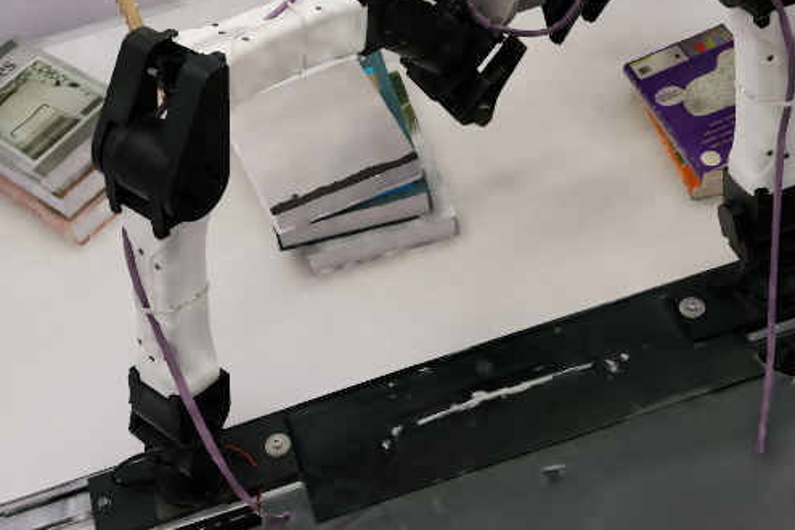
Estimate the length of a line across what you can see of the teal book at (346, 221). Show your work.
Real size ≈ 17.5 cm
Opposite edges: (279, 247), (430, 191)
Size in pixels = sqrt((430 - 279)^2 + (247 - 191)^2) = 161 px
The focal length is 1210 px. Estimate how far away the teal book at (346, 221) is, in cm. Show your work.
Depth = focal length * real size / size in pixels = 1210 * 17.5 / 161 = 131.5 cm
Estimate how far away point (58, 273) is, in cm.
139.1
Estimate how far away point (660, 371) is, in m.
1.196
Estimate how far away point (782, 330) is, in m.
1.219
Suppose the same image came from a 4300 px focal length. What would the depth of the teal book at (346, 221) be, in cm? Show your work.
Depth = focal length * real size / size in pixels = 4300 * 17.5 / 161 = 467.4 cm
